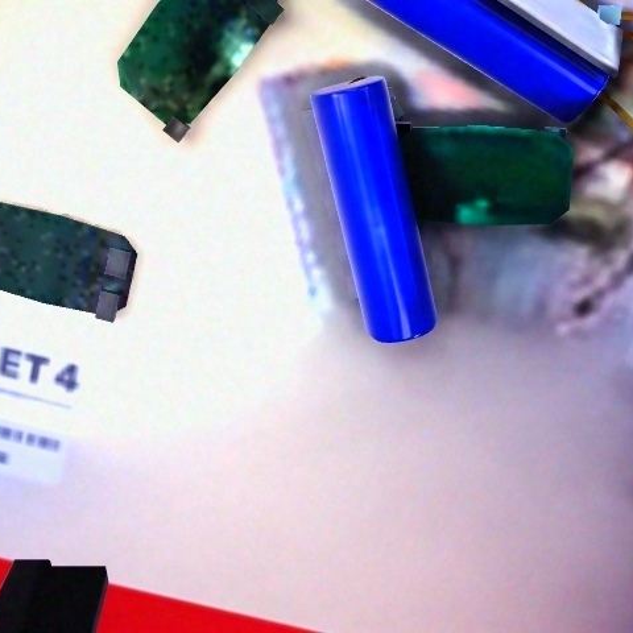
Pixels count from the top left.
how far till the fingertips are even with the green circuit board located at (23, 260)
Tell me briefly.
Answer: About 0.119 m.
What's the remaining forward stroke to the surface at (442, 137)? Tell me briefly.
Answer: It's 0.119 m.
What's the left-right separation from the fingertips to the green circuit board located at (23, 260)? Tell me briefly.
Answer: 0.092 m to the left, roughly.
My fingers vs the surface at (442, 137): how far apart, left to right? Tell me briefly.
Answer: About 0.017 m to the right, I think.
